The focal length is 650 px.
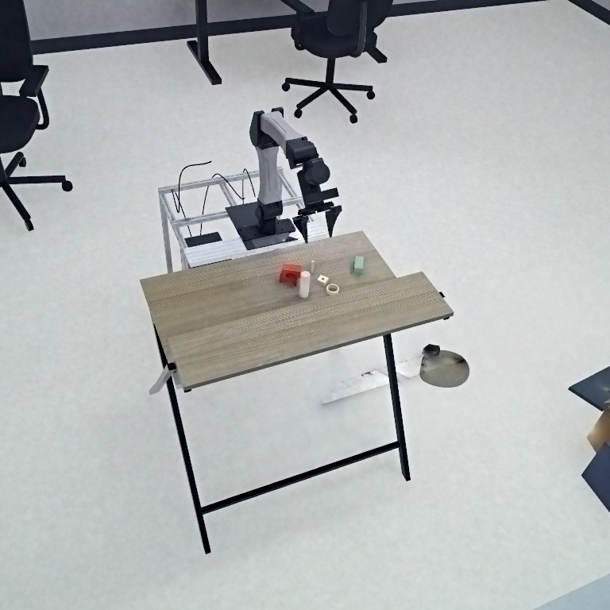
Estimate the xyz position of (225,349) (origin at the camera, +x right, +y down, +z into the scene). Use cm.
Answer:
(-21.3, 11.7, 173.7)

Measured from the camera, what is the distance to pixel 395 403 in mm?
2381

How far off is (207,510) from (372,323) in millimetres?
896

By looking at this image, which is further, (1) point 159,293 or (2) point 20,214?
(2) point 20,214

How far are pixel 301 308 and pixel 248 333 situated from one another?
0.18 metres

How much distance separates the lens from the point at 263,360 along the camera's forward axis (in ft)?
5.63

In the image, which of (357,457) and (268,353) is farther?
(357,457)

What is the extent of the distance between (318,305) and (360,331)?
15.0 centimetres

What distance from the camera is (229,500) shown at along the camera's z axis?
2224 mm

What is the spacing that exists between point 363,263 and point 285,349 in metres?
0.59

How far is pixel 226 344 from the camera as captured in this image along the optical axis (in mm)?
1749

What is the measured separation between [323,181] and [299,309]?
365mm

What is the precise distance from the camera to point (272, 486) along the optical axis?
7.453 ft

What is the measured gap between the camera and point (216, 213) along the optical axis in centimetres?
237.0

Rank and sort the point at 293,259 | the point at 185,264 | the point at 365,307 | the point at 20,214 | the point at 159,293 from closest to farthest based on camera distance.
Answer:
the point at 365,307 → the point at 159,293 → the point at 293,259 → the point at 185,264 → the point at 20,214

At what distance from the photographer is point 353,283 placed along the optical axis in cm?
214.7

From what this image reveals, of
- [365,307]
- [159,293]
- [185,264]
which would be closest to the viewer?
[365,307]

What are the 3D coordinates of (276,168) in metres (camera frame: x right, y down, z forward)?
(-0.094, -0.443, 2.122)

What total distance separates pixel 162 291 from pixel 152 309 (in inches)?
3.31

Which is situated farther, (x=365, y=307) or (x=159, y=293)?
(x=159, y=293)

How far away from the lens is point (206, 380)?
1.66 m

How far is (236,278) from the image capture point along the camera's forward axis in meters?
2.13

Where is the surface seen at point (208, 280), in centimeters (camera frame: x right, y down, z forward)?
(-31.2, -7.8, 210.9)
